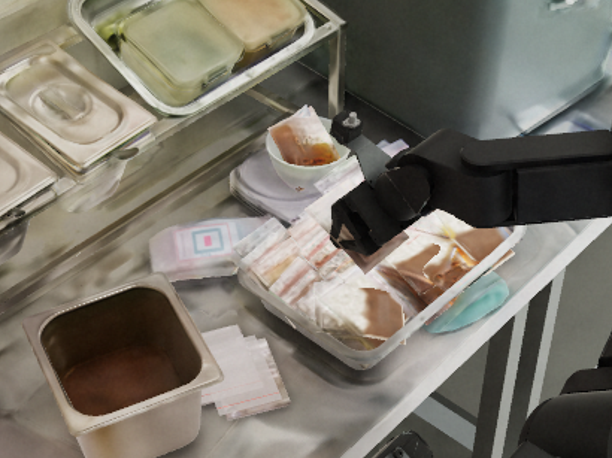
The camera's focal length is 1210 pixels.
* **Distance (the steel sauce pan at column 106, row 358, the tray at column 254, row 288):** 0.18 m
* **the spot at pixel column 181, row 61 camera depth:** 1.34 m
* **camera range to the tray at column 254, row 288:** 1.38 m
* **camera depth of the steel sauce pan at column 106, row 358:** 1.34 m
* **the spot at pixel column 297, row 67 / the spot at pixel column 526, row 75 distance:** 0.38 m
* **depth reading for the spot at pixel column 547, row 391:** 2.22 m
* **the spot at pixel column 297, row 67 distance from viewpoint:** 1.82 m
